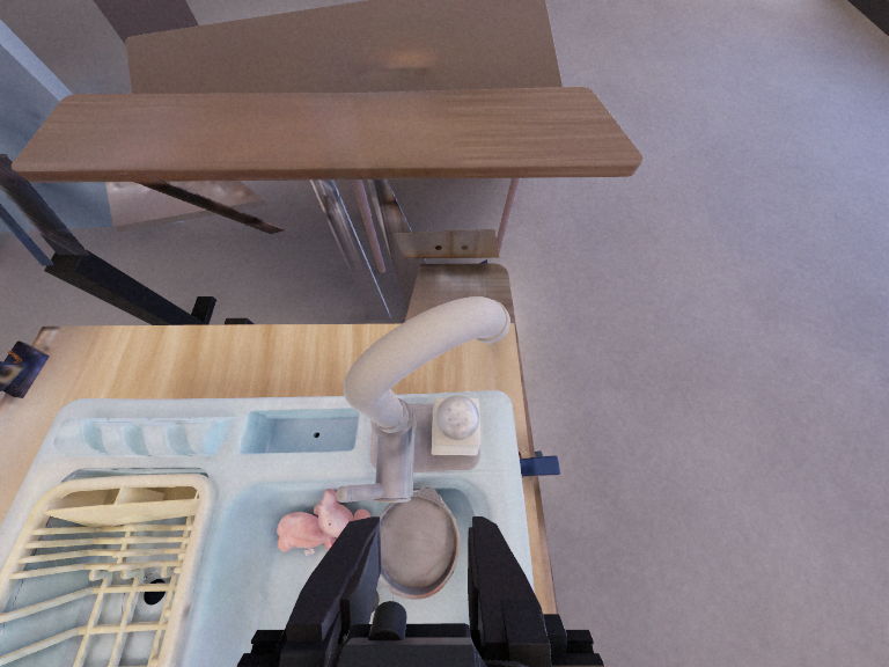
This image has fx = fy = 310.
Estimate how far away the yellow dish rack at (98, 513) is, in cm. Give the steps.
Real size ≈ 12.6 cm
Opposite edges: (107, 477), (107, 633)
Apparent size = 633 - 477 = 156 px
Distance = focal length * real size / apparent size = 310 * 12.6 / 156 = 25.0 cm
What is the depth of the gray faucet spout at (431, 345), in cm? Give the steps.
Real size ≈ 7.4 cm
Opposite edges: (359, 412), (485, 297)
Apparent size = sqrt((485 - 359)^2 + (412 - 297)^2) = 171 px
Distance = focal length * real size / apparent size = 310 * 7.4 / 171 = 13.4 cm
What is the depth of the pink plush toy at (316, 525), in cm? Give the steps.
Real size ≈ 6.3 cm
Opposite edges: (280, 549), (345, 507)
Apparent size = sqrt((345 - 280)^2 + (549 - 507)^2) = 77 px
Distance = focal length * real size / apparent size = 310 * 6.3 / 77 = 25.4 cm
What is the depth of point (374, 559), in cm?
11.8
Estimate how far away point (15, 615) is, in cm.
20.7
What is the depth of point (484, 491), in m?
0.244
